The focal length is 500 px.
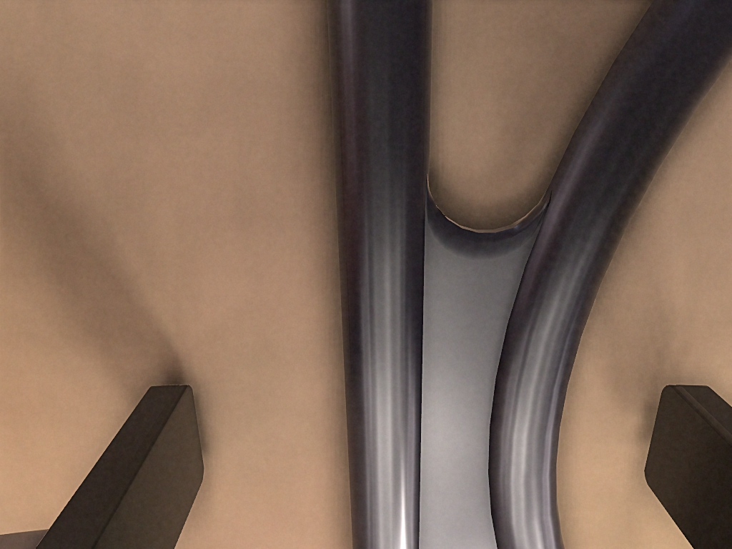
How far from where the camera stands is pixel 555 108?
7.7 centimetres

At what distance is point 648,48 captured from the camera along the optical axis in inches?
2.67

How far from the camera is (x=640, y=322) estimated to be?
0.090 metres

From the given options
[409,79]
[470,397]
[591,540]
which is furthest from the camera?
[591,540]

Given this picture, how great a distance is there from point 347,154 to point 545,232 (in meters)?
0.033

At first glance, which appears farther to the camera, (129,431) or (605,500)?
(605,500)

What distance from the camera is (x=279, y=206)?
0.082 meters

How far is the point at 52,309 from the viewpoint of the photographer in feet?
0.288

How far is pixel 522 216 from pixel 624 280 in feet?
0.074

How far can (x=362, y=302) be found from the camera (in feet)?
0.262

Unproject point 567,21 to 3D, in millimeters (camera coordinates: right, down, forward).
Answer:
(29, -37, 72)

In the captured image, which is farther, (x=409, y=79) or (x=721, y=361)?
(x=721, y=361)

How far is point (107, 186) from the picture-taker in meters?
0.080

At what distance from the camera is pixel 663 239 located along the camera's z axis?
0.085 metres

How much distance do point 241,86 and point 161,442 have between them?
0.056 meters

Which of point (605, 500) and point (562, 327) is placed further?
point (605, 500)

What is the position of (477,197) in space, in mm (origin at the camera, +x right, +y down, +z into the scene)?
(18, -13, 82)

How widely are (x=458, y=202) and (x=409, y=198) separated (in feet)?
0.039

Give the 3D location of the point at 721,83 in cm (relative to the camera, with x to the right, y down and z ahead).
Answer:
(5.4, -2.9, 7.6)

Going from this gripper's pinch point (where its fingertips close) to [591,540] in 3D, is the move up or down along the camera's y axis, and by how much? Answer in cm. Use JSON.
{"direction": "down", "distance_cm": 3.4}

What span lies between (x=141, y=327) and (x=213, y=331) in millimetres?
13

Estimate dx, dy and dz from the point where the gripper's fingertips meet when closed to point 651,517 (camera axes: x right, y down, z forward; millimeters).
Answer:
(50, 28, 2)

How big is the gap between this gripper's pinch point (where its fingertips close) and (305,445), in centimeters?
2.6

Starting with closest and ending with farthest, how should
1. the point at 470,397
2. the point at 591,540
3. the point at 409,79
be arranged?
the point at 409,79 → the point at 470,397 → the point at 591,540

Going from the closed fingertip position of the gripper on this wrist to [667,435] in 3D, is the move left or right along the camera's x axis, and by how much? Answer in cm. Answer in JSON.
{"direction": "right", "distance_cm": 4.2}

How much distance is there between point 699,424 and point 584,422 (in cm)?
2.2

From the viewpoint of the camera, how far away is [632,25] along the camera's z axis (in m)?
0.073
